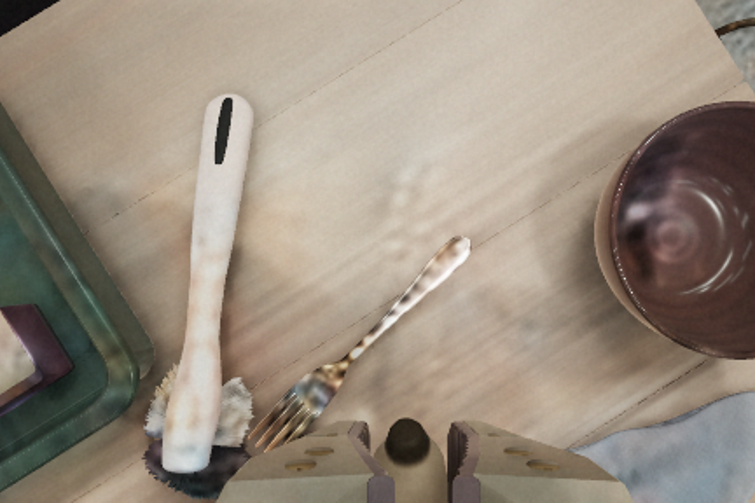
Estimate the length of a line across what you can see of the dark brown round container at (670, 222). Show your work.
True span ~ 14.0 cm
Edge pixels: (715, 103), (715, 358)
Span in pixels = 358 - 103 = 255 px
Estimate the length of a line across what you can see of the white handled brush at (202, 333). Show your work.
True span ~ 25.9 cm
Edge pixels: (194, 497), (216, 98)
Span in pixels = sqrt((216 - 194)**2 + (497 - 98)**2) = 400 px
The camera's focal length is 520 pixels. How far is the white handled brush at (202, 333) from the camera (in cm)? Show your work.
Depth = focal length * true span / span in pixels = 520 * 25.9 / 400 = 33.7 cm
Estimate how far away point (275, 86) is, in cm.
35.9
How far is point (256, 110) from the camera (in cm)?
35.9
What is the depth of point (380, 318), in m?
0.36
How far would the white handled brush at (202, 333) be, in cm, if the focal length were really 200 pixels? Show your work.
Depth = focal length * true span / span in pixels = 200 * 25.9 / 400 = 12.9 cm
